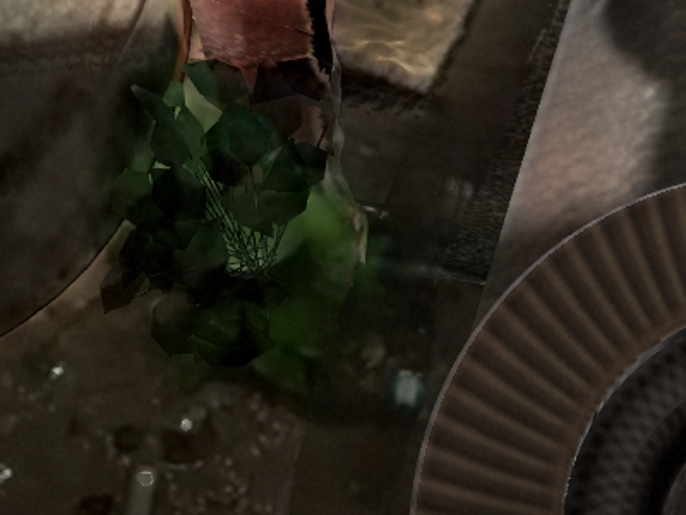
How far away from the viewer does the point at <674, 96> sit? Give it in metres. 0.364 metres
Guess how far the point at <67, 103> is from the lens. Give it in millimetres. 938 millimetres
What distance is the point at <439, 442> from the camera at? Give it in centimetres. 25.7 centimetres
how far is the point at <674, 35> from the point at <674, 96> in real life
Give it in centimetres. 1.4 centimetres
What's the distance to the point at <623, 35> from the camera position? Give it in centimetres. 36.9 centimetres
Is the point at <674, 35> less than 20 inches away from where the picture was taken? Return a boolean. true
